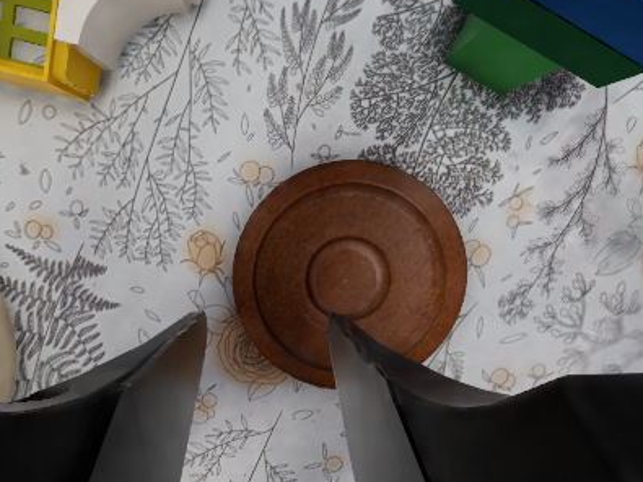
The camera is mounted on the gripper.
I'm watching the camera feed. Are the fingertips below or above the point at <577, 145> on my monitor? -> below
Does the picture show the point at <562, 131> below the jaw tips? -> no
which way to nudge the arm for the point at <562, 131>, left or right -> right
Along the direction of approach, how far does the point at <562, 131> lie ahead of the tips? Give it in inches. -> 3.1 inches
